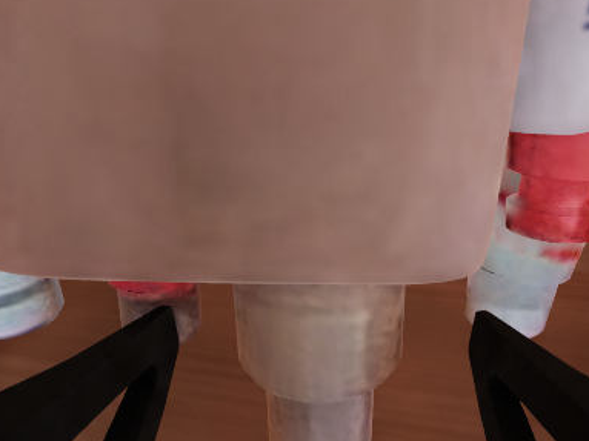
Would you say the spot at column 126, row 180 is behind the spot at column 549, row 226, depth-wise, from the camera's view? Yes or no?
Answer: no
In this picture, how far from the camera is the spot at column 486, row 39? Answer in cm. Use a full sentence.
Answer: The depth of the spot at column 486, row 39 is 6.9 cm.
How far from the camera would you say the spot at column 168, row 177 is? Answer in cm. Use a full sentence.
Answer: The spot at column 168, row 177 lies at roughly 8.4 cm from the camera.
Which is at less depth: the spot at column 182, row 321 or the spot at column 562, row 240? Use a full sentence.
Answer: Checking the spot at column 182, row 321 against the spot at column 562, row 240, the one with less depth is the spot at column 562, row 240.
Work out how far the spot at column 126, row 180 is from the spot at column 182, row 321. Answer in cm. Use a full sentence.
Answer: Taking depth into account, the spot at column 126, row 180 and the spot at column 182, row 321 are 12.6 cm apart.
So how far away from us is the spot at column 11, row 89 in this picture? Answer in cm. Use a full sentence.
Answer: As far as I can tell, the spot at column 11, row 89 is 8.4 cm from the camera.
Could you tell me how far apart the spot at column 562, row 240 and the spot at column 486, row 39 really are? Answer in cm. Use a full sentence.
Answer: The distance separating the spot at column 562, row 240 and the spot at column 486, row 39 is roughly 8.2 cm.
